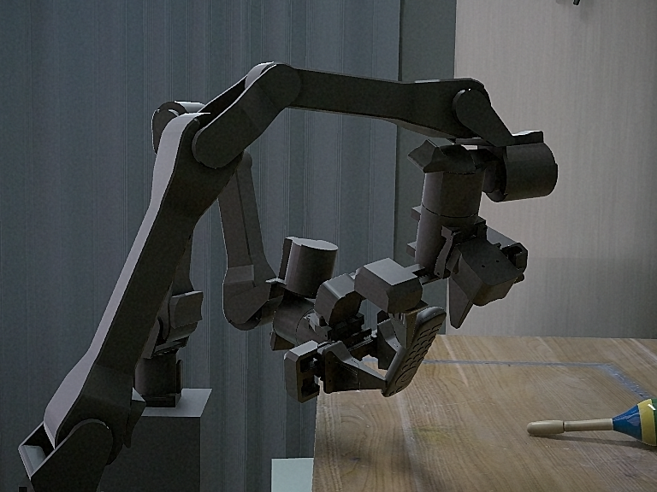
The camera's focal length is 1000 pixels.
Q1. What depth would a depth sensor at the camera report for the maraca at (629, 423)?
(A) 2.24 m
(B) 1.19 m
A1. B

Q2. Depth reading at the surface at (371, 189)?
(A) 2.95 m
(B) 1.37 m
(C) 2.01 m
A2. A

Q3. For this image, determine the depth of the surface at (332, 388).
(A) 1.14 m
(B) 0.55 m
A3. A

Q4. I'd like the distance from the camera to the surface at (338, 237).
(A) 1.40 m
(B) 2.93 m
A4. B

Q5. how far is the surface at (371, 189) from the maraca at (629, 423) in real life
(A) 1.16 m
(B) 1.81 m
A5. B

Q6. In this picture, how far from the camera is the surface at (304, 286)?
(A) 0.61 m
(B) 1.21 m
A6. B

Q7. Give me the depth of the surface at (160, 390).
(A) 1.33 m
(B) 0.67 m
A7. A

